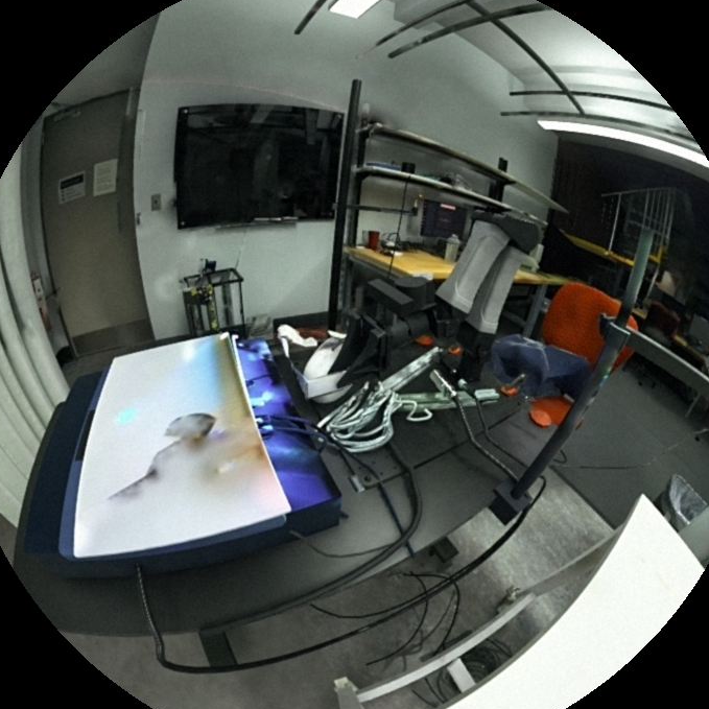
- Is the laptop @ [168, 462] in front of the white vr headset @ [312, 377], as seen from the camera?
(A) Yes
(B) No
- (A)
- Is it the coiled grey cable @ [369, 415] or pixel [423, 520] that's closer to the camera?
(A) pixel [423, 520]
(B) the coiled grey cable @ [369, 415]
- (A)
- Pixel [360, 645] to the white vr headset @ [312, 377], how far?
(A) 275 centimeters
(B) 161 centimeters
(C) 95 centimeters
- (C)
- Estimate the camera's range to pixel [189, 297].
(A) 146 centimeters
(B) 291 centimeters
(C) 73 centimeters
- (A)
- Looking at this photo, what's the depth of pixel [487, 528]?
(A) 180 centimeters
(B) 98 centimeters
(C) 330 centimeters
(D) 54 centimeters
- (B)
